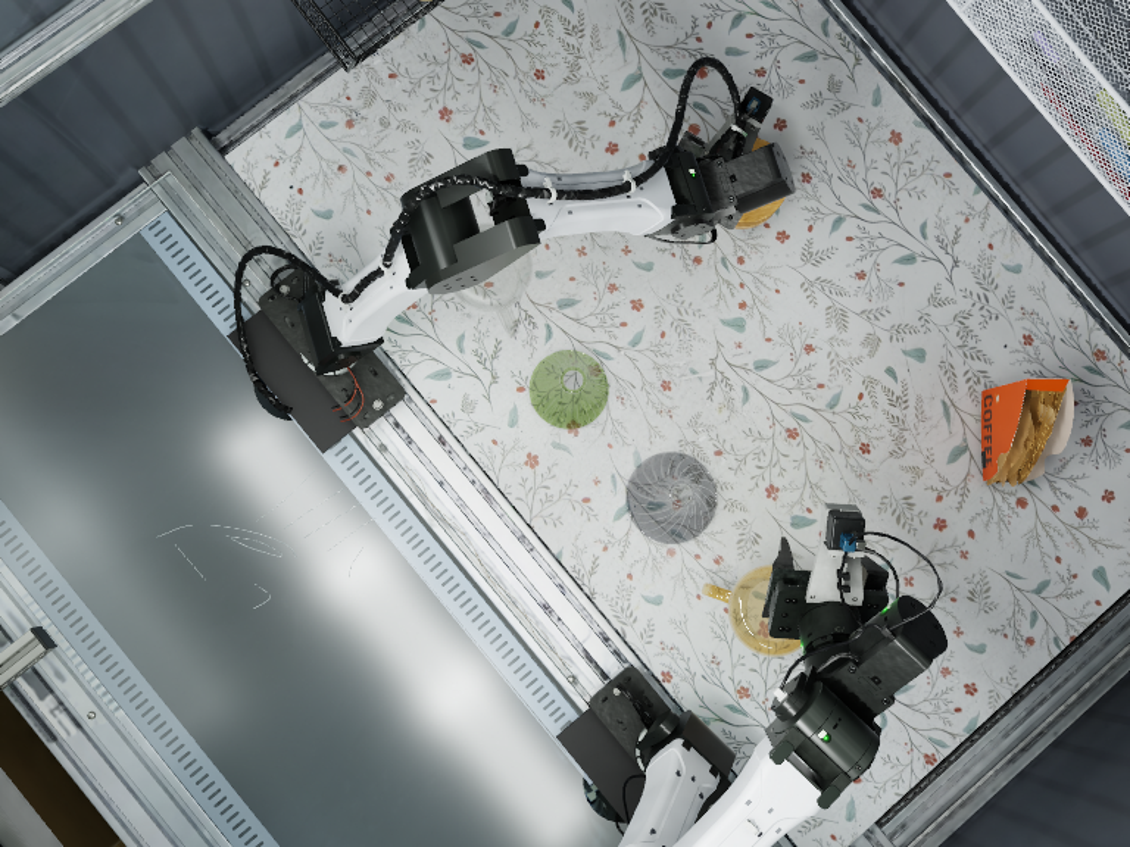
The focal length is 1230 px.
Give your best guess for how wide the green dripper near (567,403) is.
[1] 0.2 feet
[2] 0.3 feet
2
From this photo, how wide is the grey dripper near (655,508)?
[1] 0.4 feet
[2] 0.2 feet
1
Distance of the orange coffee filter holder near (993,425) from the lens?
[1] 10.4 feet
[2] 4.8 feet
2
